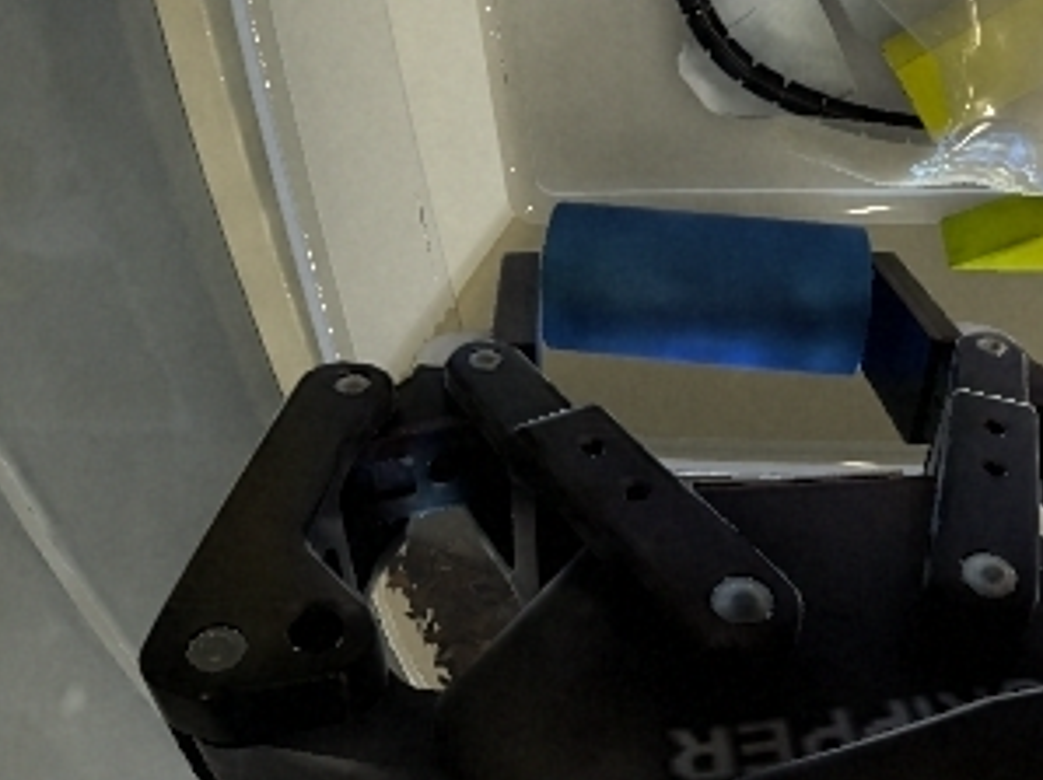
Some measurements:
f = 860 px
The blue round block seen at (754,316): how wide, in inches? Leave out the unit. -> 1.1
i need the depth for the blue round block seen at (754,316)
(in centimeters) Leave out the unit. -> 14.9
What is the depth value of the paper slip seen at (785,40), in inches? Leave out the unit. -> 10.5
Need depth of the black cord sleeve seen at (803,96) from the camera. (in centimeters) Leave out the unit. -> 27.0
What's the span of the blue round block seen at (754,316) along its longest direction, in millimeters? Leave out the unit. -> 58
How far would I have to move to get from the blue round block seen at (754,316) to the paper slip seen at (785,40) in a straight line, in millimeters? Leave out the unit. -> 149
